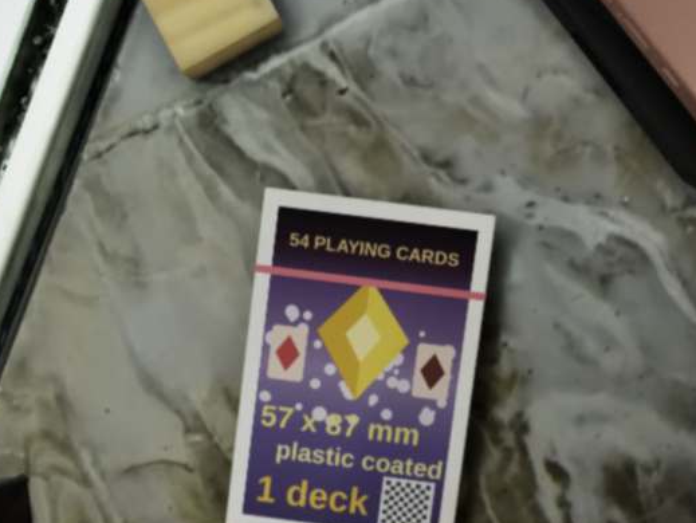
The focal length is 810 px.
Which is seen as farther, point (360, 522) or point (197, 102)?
point (197, 102)

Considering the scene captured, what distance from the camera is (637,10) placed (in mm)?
195

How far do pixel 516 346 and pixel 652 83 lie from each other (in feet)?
0.259

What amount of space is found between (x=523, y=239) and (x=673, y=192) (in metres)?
0.043

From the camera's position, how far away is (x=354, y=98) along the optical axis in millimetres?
231

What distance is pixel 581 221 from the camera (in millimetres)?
228

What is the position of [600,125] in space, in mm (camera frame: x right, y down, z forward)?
(70, -38, 228)

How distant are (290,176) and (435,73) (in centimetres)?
5.0

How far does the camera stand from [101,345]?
0.770ft

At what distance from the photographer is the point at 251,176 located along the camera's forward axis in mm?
232

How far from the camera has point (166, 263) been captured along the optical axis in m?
0.234

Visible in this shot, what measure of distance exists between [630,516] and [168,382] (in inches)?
5.44

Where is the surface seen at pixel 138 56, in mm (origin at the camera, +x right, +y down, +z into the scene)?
(-60, -58, 234)

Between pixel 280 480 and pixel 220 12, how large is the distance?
125mm

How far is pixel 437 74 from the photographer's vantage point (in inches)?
9.03

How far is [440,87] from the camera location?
22.9cm

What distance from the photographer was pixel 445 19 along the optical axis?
0.229m

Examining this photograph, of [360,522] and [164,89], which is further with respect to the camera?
[164,89]

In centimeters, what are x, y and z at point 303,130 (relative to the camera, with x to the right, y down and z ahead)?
(-1.3, -3.7, 23.1)

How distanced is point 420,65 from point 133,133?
3.30 inches

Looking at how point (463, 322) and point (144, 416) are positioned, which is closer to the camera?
point (463, 322)
